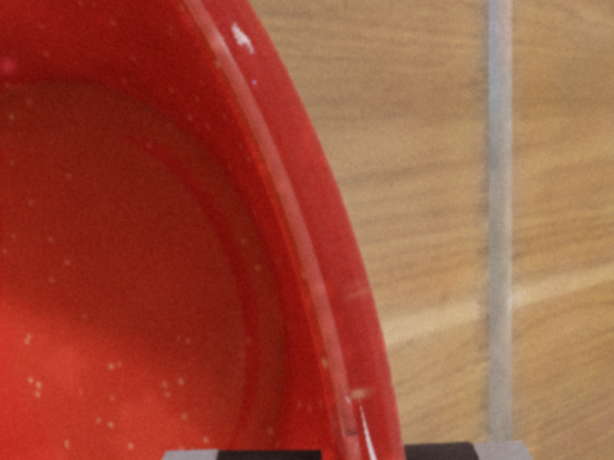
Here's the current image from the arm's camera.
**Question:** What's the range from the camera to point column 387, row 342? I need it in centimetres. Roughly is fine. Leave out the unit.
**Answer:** 40

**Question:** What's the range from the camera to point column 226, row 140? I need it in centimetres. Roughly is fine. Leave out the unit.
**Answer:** 13

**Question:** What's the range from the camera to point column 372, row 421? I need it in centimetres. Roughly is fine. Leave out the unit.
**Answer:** 7

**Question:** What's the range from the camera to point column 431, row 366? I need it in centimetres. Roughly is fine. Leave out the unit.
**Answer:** 43

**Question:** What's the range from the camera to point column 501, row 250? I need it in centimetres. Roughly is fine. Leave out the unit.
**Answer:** 45

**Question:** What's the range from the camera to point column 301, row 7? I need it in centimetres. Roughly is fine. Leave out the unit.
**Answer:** 35

